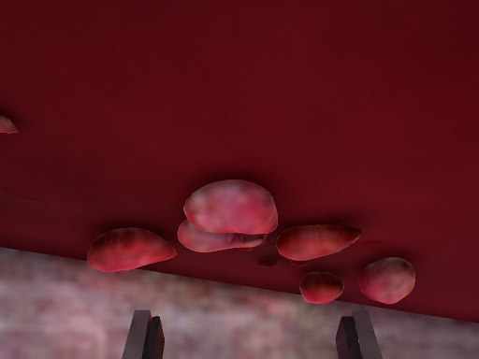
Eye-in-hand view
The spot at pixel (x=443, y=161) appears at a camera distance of 5.6 in.
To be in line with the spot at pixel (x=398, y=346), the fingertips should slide 3.5 in right.
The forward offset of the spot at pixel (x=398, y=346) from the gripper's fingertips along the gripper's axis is 2.5 in.
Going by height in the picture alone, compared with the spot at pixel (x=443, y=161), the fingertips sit lower.
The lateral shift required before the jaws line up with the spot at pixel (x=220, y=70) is 0.3 in left.
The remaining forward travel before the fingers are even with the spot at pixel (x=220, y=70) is 1.5 in.
